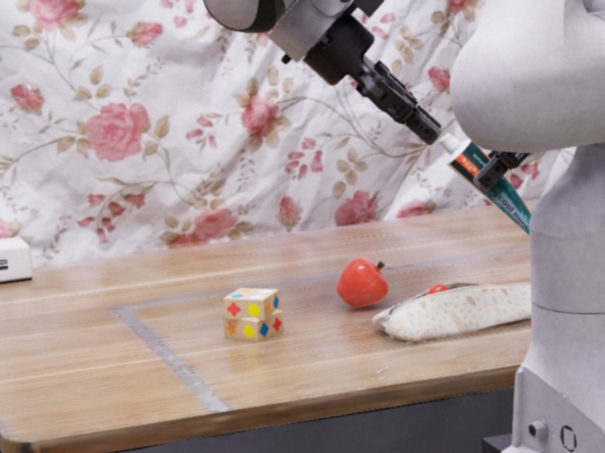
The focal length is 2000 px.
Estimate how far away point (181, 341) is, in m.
2.263
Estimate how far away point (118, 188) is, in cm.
264.7
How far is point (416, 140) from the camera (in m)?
2.799
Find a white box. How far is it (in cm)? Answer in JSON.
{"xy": [16, 267], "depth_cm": 258.4}
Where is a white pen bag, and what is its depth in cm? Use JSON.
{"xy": [412, 319], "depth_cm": 219.1}
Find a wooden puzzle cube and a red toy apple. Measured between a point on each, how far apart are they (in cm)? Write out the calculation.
Wooden puzzle cube: pixel (262, 311), depth ~ 222.8 cm
Red toy apple: pixel (357, 286), depth ~ 232.7 cm
Offset across the image ~ 11.5 cm
Depth offset = 232.7 - 222.8 = 9.9 cm
Distance = sqrt(offset across the image**2 + depth offset**2) = sqrt(11.5**2 + 9.9**2) = 15.2 cm
